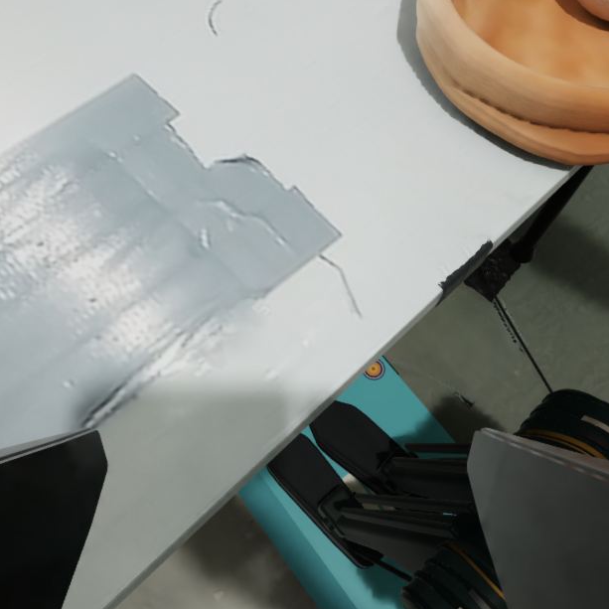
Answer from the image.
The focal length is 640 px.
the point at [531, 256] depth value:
49.7 inches
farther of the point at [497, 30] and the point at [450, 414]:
the point at [450, 414]
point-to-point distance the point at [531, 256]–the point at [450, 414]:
14.3 inches
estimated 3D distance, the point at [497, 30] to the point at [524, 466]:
16.1 inches
